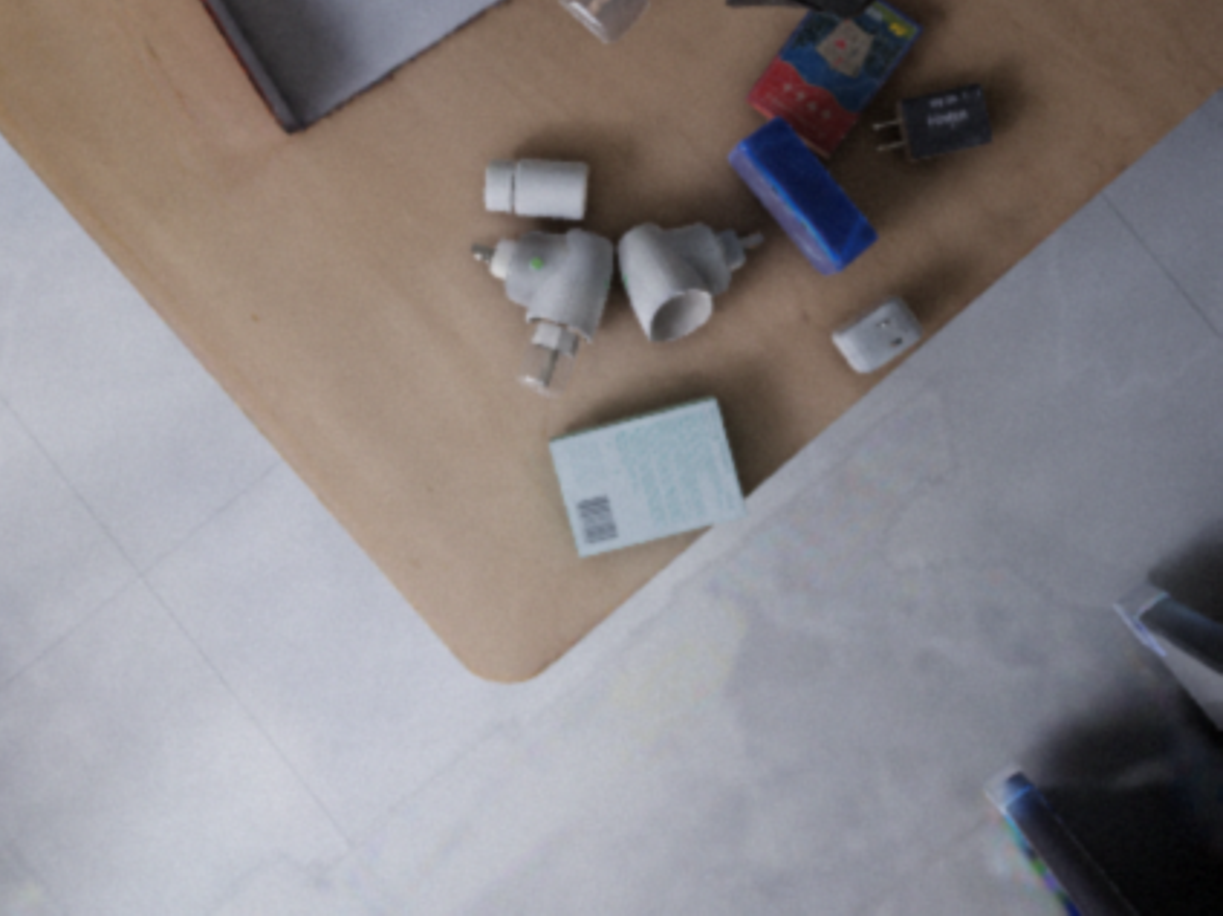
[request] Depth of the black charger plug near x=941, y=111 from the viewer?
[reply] 0.809 metres
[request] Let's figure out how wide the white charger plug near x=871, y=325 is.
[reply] 0.044 metres
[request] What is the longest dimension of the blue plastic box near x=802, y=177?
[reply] 0.088 metres
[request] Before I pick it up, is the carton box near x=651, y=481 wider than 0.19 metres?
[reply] no
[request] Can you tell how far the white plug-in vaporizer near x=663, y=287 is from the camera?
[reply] 0.792 metres
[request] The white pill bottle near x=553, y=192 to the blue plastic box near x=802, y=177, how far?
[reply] 0.140 metres
